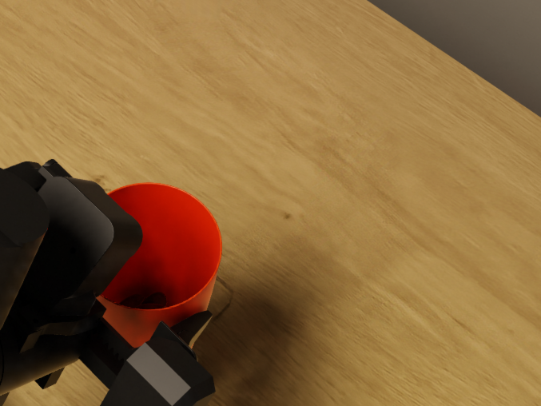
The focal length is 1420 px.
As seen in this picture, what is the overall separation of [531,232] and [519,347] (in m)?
0.090

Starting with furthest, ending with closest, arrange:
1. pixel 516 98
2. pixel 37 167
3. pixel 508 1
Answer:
pixel 516 98
pixel 508 1
pixel 37 167

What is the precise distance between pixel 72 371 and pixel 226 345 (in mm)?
102

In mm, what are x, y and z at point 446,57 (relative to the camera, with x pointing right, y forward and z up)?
(131, 1065, 108)

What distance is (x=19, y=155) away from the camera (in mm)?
996

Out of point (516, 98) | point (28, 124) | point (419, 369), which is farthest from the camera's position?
point (516, 98)

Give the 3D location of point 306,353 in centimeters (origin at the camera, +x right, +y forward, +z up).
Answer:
(2.4, 93.3, -9.9)

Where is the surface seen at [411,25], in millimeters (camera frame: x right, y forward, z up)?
(166, 1681, 209)

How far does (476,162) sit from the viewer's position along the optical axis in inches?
40.11

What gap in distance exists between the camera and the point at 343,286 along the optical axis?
0.961m

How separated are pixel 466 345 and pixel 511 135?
0.174 meters

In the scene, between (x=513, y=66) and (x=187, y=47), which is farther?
(x=513, y=66)

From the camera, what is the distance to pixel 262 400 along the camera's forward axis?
3.000ft

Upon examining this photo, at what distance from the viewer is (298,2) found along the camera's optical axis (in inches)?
42.59

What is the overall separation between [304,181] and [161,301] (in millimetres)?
179

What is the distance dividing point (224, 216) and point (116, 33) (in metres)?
0.176

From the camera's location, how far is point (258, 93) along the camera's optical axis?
1036 millimetres

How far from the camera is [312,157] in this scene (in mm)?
1012

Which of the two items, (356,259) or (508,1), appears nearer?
(356,259)

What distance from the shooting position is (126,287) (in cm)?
86.9

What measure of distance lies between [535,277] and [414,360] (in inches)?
4.22

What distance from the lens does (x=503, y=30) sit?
1.586 meters

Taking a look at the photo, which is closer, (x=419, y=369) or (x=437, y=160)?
(x=419, y=369)
